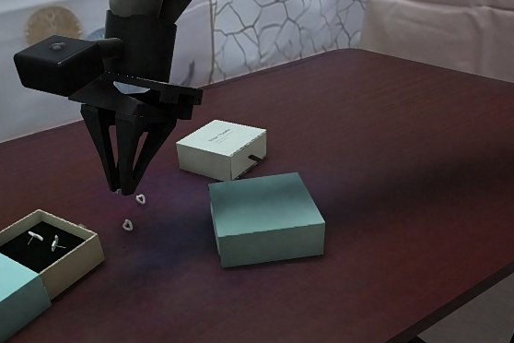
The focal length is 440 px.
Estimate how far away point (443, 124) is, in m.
0.588
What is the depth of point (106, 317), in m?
0.359
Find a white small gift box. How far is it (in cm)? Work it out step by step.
Position in the image: (220, 151)
Endpoints: (177, 142), (263, 159)
Span in the image = sqrt((263 - 177)^2 + (159 - 142)^2) = 88 px
Real span ≈ 10.6 cm
Depth = focal length * real span / span in the image = 440 * 10.6 / 88 = 53.0 cm
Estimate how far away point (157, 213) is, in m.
0.478
